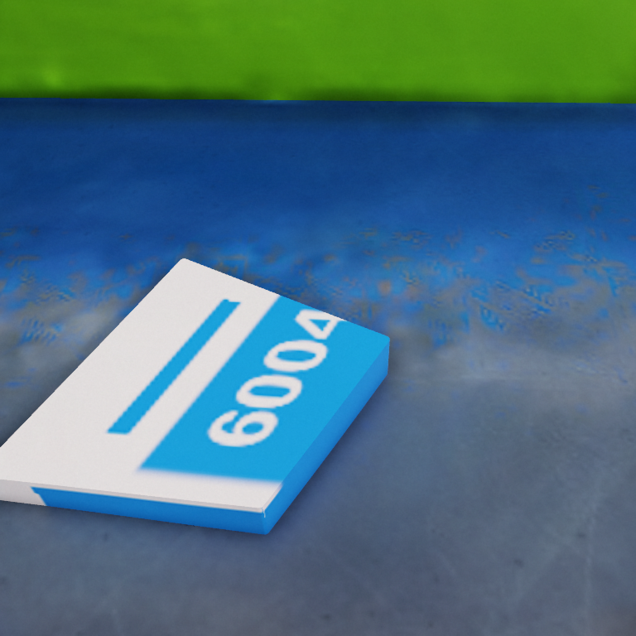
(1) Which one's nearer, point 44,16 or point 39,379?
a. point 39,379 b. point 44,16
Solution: a
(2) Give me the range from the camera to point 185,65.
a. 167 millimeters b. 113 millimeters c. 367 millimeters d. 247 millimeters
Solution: d
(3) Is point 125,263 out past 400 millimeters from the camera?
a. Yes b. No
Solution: b
